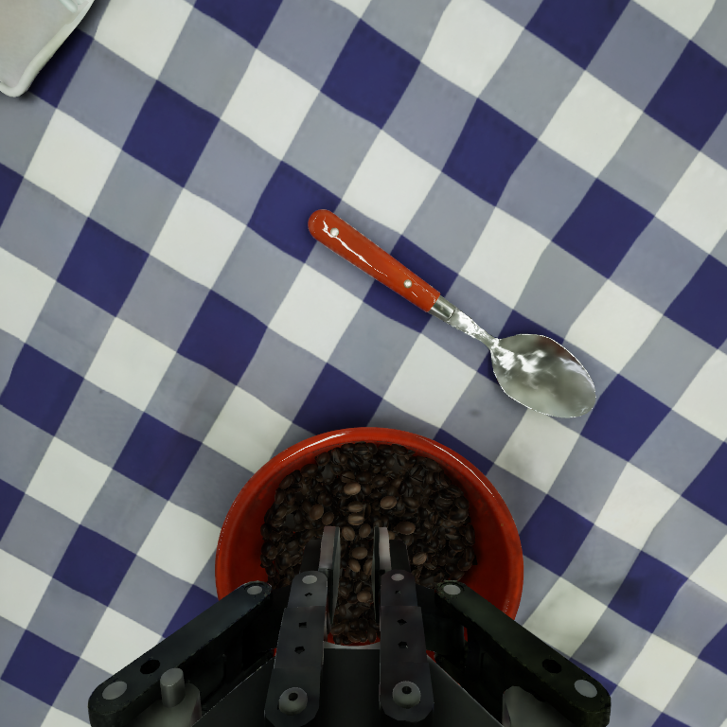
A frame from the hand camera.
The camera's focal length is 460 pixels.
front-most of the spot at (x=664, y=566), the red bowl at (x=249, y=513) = the red bowl at (x=249, y=513)
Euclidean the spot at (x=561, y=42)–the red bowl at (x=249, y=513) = 312 mm
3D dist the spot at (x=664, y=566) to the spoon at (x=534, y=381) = 156 mm
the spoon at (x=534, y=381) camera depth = 278 mm
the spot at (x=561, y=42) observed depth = 257 mm
